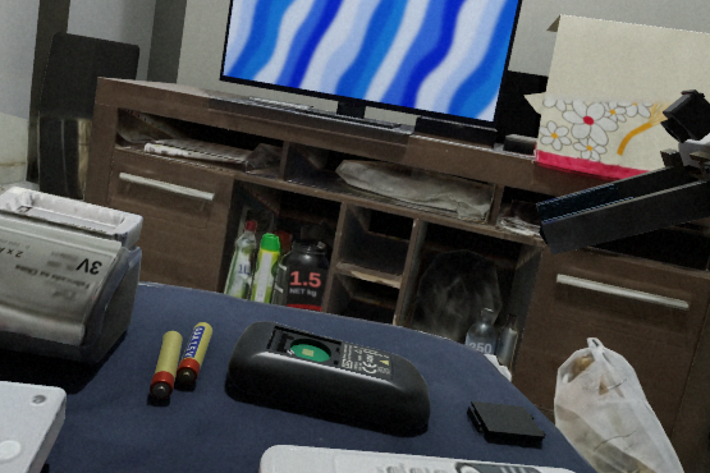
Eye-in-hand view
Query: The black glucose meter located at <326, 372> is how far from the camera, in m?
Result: 0.272 m
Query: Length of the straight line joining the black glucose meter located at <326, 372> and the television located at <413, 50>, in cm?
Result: 127.4 cm
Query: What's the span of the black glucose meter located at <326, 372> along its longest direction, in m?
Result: 0.094 m
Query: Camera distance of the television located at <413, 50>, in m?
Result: 1.461 m
